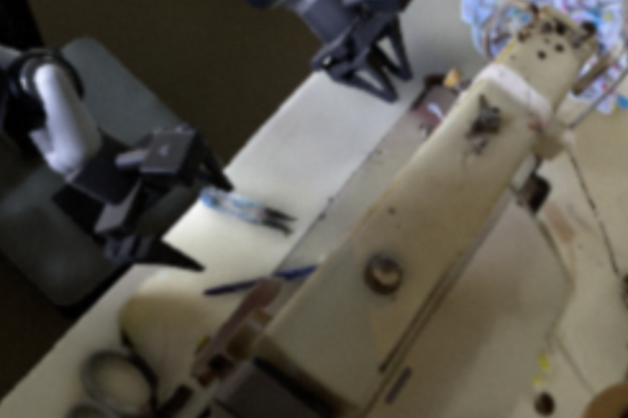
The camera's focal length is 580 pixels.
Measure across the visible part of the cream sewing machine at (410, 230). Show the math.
Physical size ≈ 17.5 cm
Edges: (344, 187), (466, 267)
Size in pixels = √((466 − 344)² + (267 − 187)²) = 146 px
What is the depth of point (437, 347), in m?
0.659
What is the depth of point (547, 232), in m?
0.740
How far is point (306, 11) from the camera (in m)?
0.630
